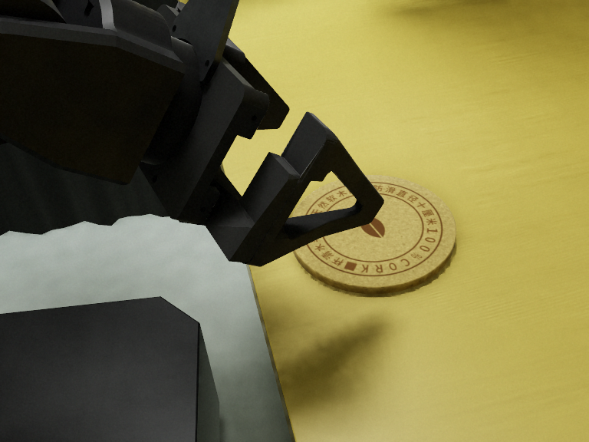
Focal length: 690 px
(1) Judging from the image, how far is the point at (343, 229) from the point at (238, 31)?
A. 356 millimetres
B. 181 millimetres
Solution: A. 356 millimetres
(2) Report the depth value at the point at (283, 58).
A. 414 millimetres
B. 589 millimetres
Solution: B. 589 millimetres
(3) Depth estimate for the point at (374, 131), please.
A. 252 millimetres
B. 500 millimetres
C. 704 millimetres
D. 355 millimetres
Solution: B. 500 millimetres
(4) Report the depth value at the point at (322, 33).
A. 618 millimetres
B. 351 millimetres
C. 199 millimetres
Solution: A. 618 millimetres
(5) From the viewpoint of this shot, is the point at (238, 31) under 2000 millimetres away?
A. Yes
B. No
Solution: A. Yes
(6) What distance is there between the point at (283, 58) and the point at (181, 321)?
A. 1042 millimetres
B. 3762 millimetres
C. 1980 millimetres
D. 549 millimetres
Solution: D. 549 millimetres
